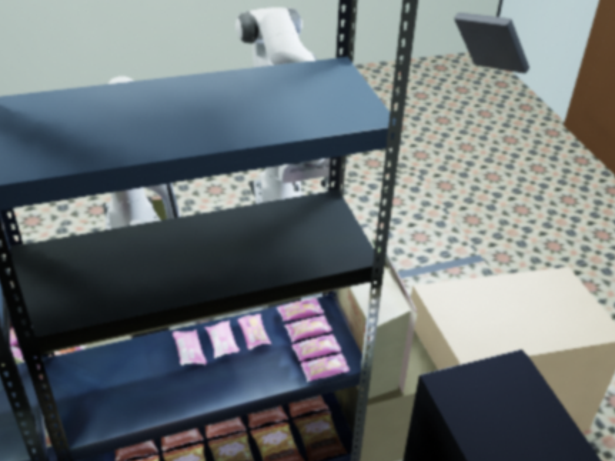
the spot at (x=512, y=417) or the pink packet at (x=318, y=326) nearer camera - The spot at (x=512, y=417)
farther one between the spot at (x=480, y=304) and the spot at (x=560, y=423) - The spot at (x=480, y=304)
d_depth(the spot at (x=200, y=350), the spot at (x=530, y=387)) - 1.0 ft
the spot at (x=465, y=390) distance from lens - 6.5 ft
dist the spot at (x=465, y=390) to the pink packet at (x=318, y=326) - 1.8 ft
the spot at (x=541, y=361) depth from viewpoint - 8.0 ft
